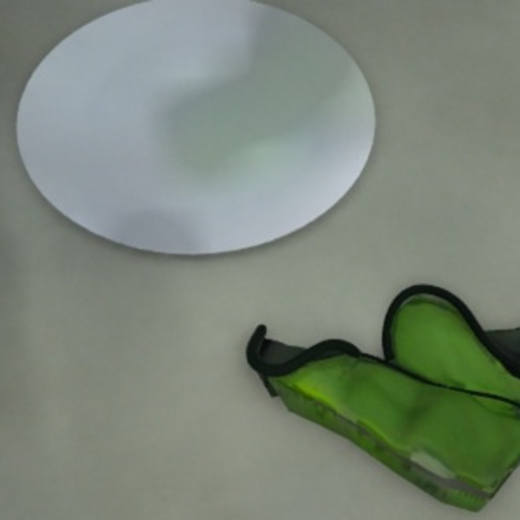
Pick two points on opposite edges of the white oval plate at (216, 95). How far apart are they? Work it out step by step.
Real size ≈ 27.3 cm
Edges: (17, 126), (374, 126)
Size in the image = 374 − 17 = 357 px
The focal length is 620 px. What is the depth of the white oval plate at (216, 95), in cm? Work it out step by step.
Distance from the camera = focal length × real size ÷ size in the image = 620 × 27.3 ÷ 357 = 47.4 cm
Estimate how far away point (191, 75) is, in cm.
51.7
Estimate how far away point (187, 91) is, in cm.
50.8
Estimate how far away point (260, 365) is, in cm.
37.0
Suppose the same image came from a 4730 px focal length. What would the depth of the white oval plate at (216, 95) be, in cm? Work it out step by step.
Distance from the camera = focal length × real size ÷ size in the image = 4730 × 27.3 ÷ 357 = 361.7 cm
